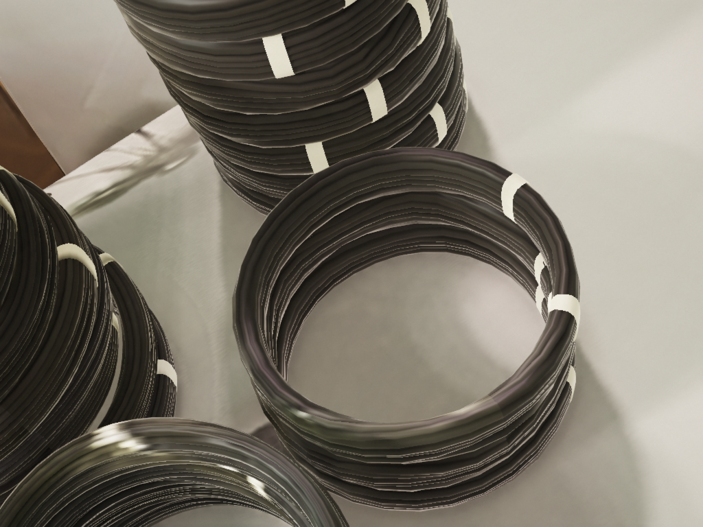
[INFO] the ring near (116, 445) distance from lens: 64.5 centimeters
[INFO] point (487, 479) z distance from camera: 71.9 centimeters
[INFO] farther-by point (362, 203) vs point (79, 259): 11.0 centimeters
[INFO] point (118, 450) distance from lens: 64.9 centimeters
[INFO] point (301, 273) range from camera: 82.2 centimeters
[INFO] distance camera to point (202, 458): 64.7 centimeters
